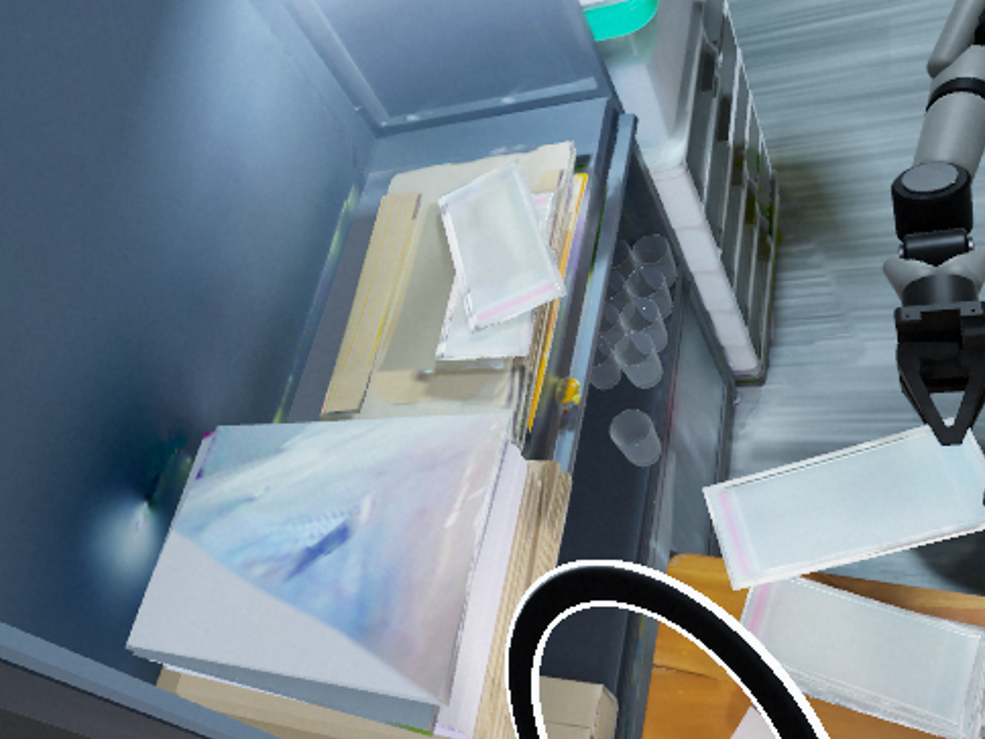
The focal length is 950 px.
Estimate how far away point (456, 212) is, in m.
1.027
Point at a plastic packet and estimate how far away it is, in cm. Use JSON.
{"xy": [851, 654], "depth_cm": 89.7}
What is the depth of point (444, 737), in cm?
69.5
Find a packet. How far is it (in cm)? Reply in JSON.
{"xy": [890, 499], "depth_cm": 73.9}
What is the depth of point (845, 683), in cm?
88.7
